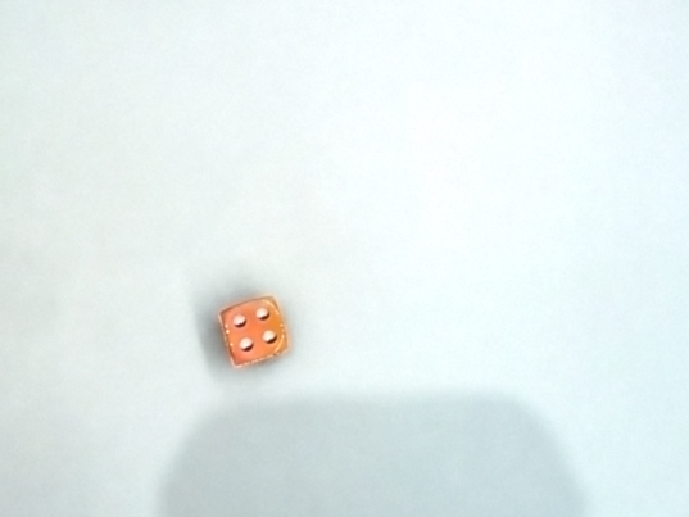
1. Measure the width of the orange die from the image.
Close to 1.2 centimetres.
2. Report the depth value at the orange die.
Roughly 17.8 centimetres from the viewpoint.
